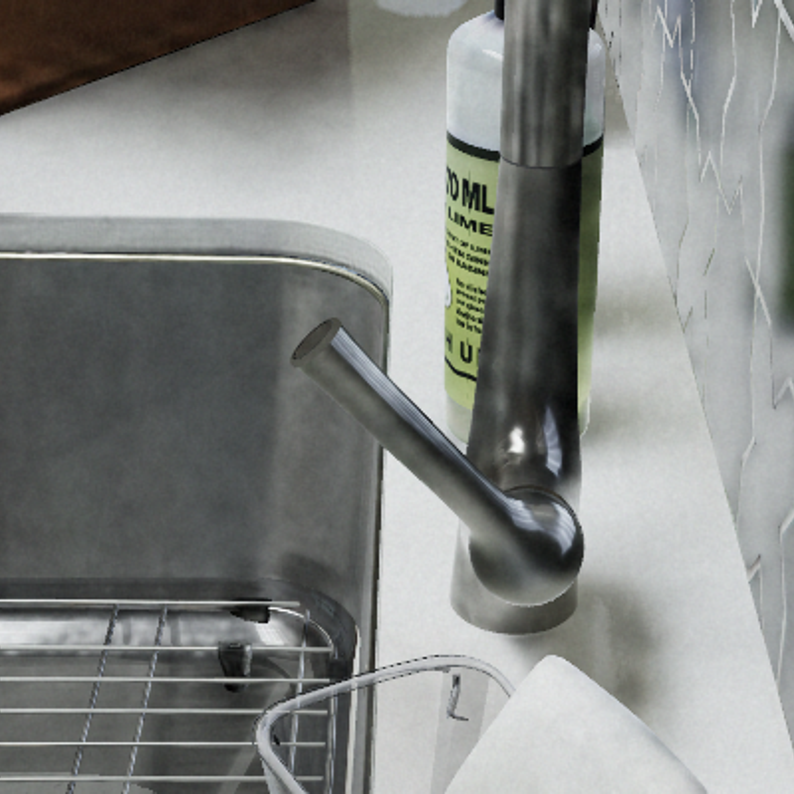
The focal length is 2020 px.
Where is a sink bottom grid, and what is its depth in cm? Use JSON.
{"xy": [231, 654], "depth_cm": 107.7}
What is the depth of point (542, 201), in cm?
65.9
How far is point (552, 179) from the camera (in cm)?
65.6
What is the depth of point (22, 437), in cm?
108.2
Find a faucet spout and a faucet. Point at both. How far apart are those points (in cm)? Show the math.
Faucet spout: at (542, 120), depth ≈ 64.7 cm
Faucet: at (519, 382), depth ≈ 68.2 cm
Gap across the image ≈ 8.4 cm
Depth gap = 68.2 − 64.7 = 3.5 cm
Total distance = √(gap across the image² + depth gap²) = √(8.4² + 3.5²) = 9.1 cm
